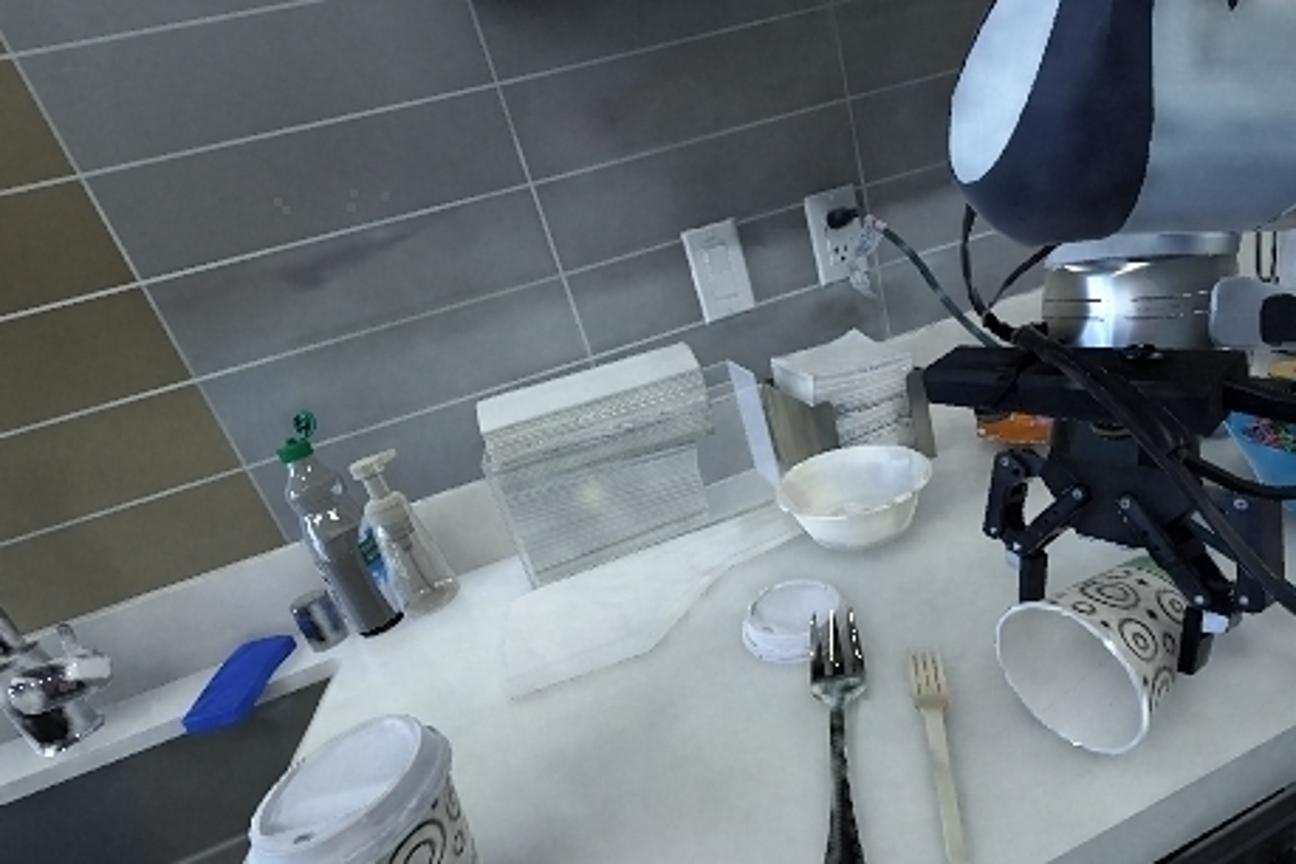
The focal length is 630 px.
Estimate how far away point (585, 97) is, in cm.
70.5
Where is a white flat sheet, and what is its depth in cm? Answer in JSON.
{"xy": [642, 605], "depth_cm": 61.1}
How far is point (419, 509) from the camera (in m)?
0.750
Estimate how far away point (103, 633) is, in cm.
68.9
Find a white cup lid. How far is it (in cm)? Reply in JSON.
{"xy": [766, 628], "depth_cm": 50.2}
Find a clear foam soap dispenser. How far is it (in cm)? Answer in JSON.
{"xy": [413, 588], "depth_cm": 69.3}
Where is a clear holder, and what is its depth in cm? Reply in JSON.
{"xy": [594, 498], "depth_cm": 69.2}
